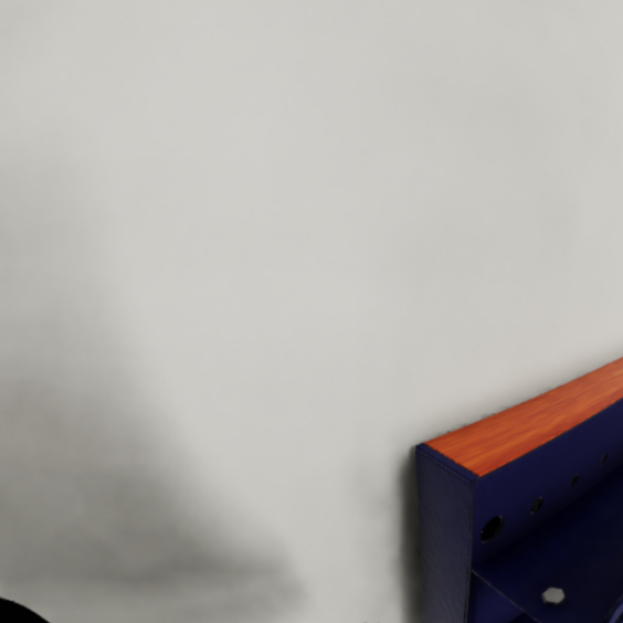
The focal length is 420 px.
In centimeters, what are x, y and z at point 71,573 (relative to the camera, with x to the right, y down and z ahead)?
(-7.5, 7.4, 9.4)

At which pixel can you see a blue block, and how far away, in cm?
(613, 577), 8.3 cm

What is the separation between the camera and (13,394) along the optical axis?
0.09 metres

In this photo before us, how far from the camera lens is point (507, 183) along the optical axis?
13.4cm

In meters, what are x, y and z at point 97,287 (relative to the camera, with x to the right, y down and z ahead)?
(-0.052, -0.006, 0.093)

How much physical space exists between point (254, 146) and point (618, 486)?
0.18 m

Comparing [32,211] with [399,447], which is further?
[399,447]

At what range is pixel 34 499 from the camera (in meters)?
0.09

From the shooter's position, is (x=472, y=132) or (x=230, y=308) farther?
(x=472, y=132)

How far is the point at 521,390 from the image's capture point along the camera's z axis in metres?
0.15

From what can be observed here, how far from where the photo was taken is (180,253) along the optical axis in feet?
0.33

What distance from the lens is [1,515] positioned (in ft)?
0.28

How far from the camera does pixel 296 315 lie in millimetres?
112

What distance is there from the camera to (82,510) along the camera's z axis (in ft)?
0.31

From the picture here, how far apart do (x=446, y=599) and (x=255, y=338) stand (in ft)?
0.39

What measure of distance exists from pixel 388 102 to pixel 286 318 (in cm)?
7.1
